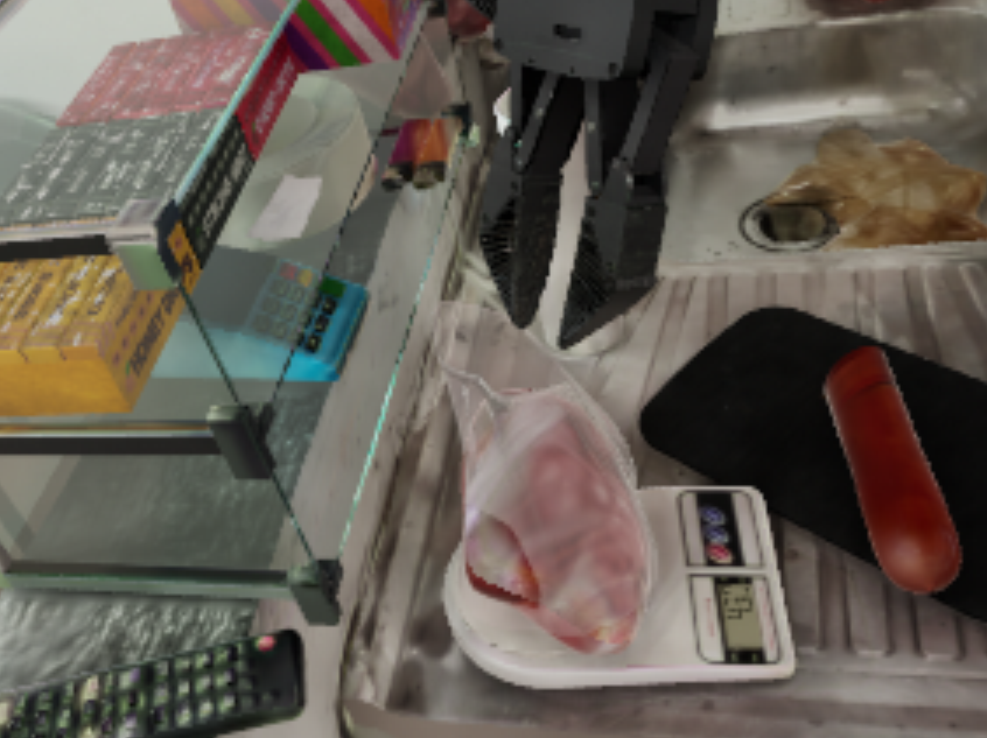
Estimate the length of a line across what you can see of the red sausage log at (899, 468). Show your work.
Real size ≈ 4.5 cm
Edges: (854, 486), (926, 458)
Size in the image = √((926 − 854)² + (486 − 458)²) = 77 px
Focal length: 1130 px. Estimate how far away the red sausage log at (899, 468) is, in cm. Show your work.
Distance from the camera = focal length × real size ÷ size in the image = 1130 × 4.5 ÷ 77 = 66.0 cm
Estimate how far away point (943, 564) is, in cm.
64.0
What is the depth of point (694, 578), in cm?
69.1
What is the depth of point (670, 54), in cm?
45.7
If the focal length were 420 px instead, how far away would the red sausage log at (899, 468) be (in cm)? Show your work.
Distance from the camera = focal length × real size ÷ size in the image = 420 × 4.5 ÷ 77 = 24.5 cm
